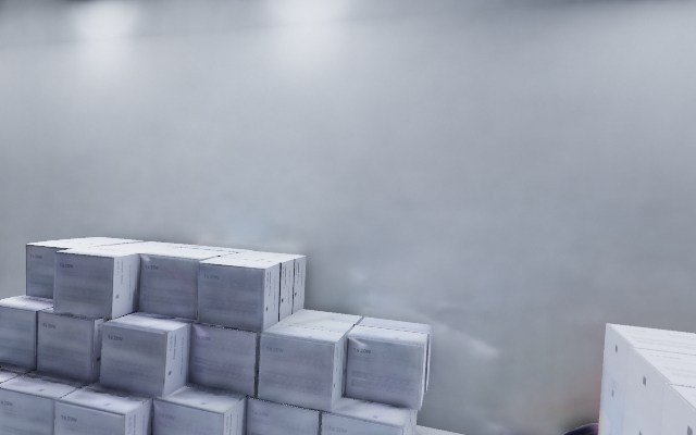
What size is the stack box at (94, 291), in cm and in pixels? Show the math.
Real size ≈ 9.1 cm
Endpoints: (94, 315), (96, 249)
Size in pixels = √((96 - 94)² + (315 - 249)²) = 66 px
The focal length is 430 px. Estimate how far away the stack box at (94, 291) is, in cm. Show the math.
Depth = focal length · real size / size in pixels = 430 · 9.1 / 66 = 59.3 cm
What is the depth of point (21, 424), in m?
0.52
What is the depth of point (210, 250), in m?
0.67
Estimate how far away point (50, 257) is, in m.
0.64
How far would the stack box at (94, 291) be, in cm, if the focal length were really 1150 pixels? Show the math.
Depth = focal length · real size / size in pixels = 1150 · 9.1 / 66 = 158.6 cm
